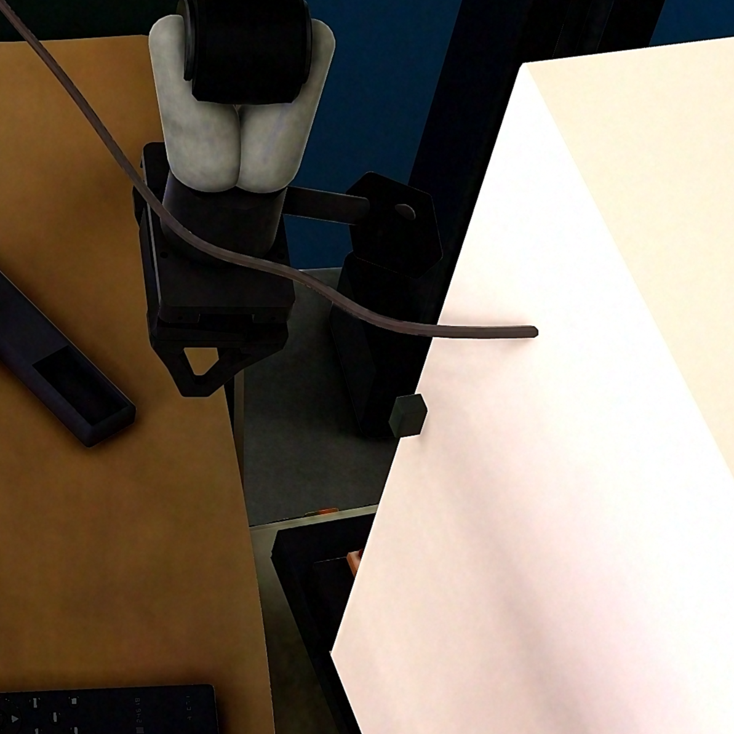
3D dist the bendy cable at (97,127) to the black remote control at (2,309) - 0.31 meters
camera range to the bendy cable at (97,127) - 1.42 meters
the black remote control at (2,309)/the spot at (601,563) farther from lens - the black remote control at (2,309)
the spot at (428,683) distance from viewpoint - 1.26 meters
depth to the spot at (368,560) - 1.30 meters
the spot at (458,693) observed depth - 1.23 meters
